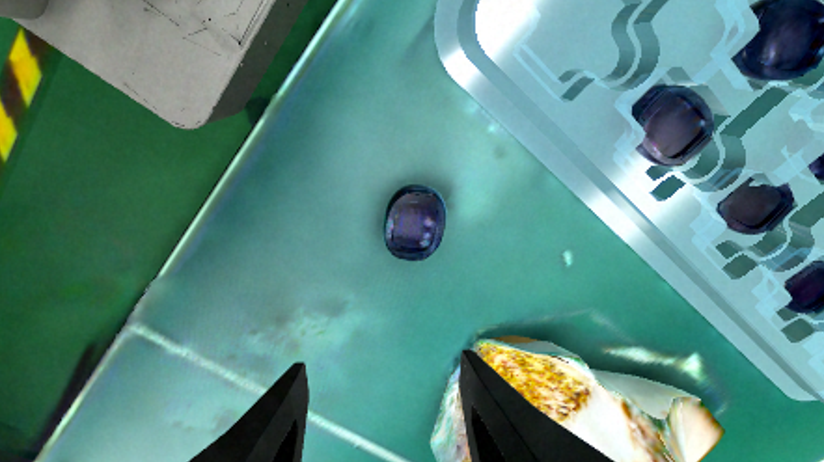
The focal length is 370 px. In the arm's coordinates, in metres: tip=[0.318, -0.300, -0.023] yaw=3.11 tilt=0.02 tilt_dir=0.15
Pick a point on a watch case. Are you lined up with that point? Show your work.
Watch case: at (793, 34)
Going straight down, the gripper lands at: (385, 273)
Error right in the image ~ 0.132 m
Error up in the image ~ 0.093 m
Image right, in the arm's axes = (cos(yaw), sin(yaw)) = (cos(3.11), sin(3.11)) = (-1.000, 0.032)
Image up, in the arm's axes = (-sin(yaw), cos(yaw)) = (-0.032, -1.000)
Move = error right * image right + error up * image up = 0.132 * (-1.000, 0.032) + 0.093 * (-0.032, -1.000) = (-0.135, -0.089) m
Goal = tip + move = (0.318, -0.300) + (-0.135, -0.089) = (0.183, -0.389) m
Distance to move = sqrt((-0.135)**2 + (-0.089)**2) = 0.162 m
Lined up (within 0.02 m)? 0.162 >= 0.02, so no
